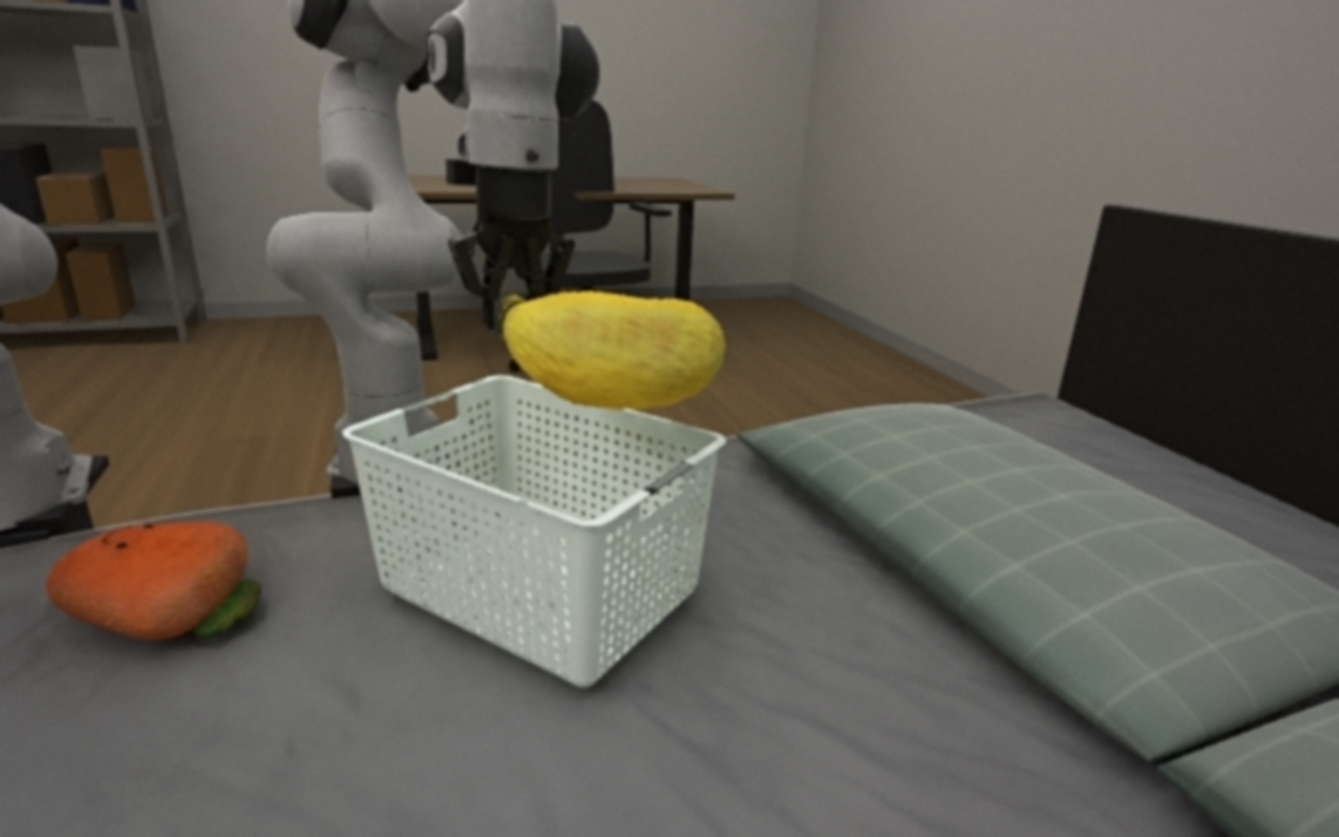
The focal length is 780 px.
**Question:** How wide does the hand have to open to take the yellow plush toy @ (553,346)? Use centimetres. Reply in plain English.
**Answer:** That'd be about 11.0 centimetres.

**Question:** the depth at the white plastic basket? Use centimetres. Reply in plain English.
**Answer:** It's roughly 70.4 centimetres from the lens.

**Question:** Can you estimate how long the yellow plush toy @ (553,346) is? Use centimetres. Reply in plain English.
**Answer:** 22.2 centimetres end to end.

